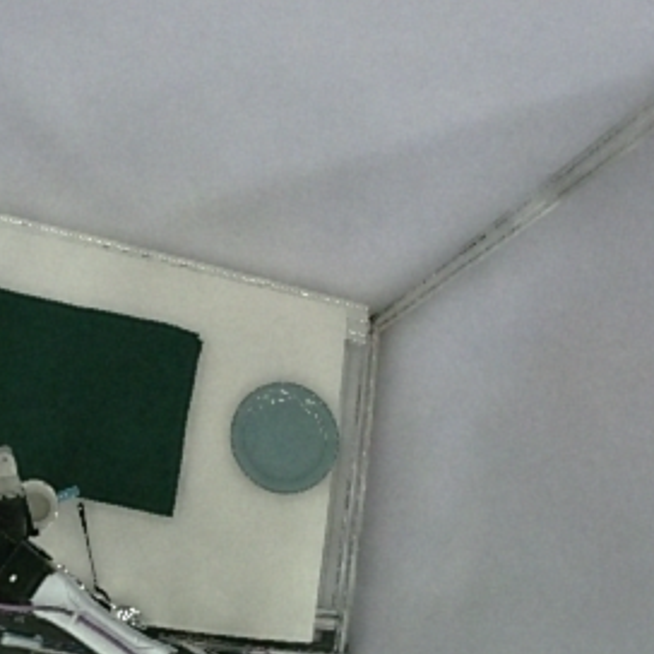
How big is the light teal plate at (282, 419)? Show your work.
Actual span ~ 22.0 cm
Edge pixels: (284, 382), (284, 494)
Span in pixels = 494 - 382 = 112 px
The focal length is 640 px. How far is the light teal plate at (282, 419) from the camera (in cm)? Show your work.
Depth = focal length * actual span / span in pixels = 640 * 22.0 / 112 = 125.7 cm
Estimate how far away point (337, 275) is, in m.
1.30
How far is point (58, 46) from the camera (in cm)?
76.4
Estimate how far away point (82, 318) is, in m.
1.19
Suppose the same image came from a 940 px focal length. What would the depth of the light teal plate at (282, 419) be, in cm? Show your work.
Depth = focal length * actual span / span in pixels = 940 * 22.0 / 112 = 184.6 cm
